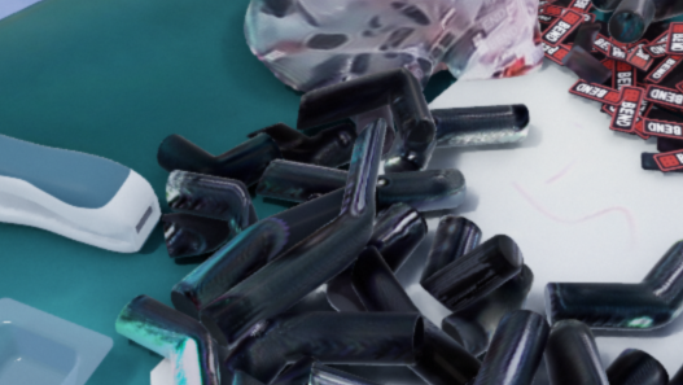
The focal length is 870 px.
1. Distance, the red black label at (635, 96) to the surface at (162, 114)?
292 mm
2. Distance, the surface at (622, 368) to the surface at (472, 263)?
79 mm
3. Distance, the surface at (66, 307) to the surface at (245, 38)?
247 mm
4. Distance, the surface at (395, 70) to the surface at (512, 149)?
86 mm
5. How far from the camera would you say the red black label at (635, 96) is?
532 mm
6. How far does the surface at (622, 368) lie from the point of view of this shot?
381 mm
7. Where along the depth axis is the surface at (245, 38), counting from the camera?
609 mm
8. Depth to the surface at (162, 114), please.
552 mm
